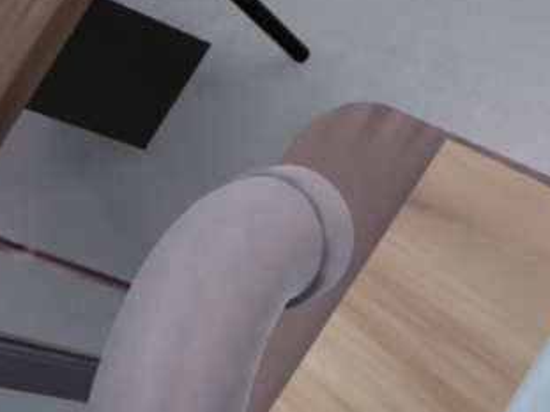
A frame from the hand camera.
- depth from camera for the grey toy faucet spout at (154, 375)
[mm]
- Maybe 91 millimetres.
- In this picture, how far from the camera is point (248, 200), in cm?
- That's 10.9 centimetres.
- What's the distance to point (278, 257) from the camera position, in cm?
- Depth: 10.5 centimetres.
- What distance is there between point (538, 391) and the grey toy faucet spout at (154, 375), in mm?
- The distance is about 162 millimetres.
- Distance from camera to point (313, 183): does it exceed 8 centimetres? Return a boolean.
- True
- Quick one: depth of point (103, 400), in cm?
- I'd say 9.2 centimetres.
